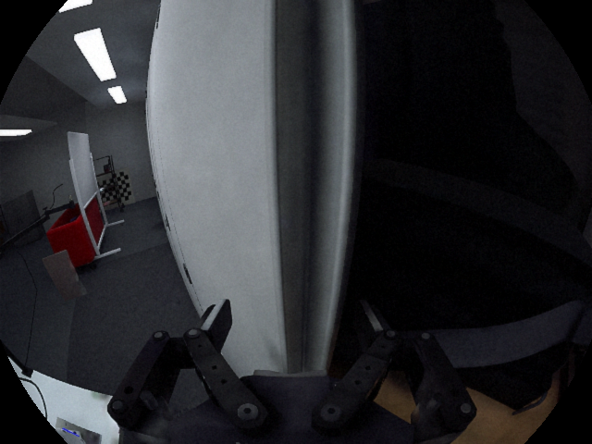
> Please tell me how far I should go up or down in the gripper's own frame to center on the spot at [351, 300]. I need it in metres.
Go 0.061 m down.
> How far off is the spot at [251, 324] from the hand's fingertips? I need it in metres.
It measures 0.058 m.
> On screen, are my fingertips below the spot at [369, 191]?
Yes.
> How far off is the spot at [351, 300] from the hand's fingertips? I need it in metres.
It measures 0.139 m.
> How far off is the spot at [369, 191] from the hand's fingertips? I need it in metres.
It measures 0.204 m.
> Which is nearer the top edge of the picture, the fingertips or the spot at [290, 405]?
The fingertips are closer to the top edge than the spot at [290, 405].
